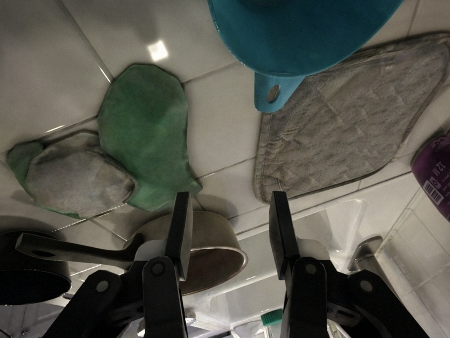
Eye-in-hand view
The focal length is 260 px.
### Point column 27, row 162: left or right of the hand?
left

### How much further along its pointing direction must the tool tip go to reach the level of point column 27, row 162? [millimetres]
54

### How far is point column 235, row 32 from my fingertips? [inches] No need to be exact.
3

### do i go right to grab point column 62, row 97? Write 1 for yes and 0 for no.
0

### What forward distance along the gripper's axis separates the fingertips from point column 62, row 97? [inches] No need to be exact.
3

